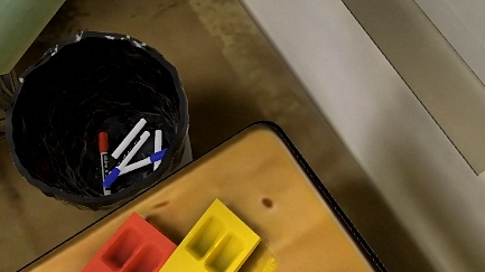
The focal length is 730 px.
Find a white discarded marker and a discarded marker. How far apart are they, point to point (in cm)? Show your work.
White discarded marker: at (113, 157), depth ≈ 146.2 cm
Discarded marker: at (115, 171), depth ≈ 143.1 cm
Difference across the image ≈ 2.7 cm
Depth difference = 146.2 - 143.1 = 3.1 cm
Straight-line distance = sqrt(difference across the image^2 + depth difference^2) = sqrt(2.7^2 + 3.1^2) = 4.1 cm
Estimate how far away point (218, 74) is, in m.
1.571
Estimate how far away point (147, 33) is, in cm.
160.8
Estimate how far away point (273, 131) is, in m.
0.752
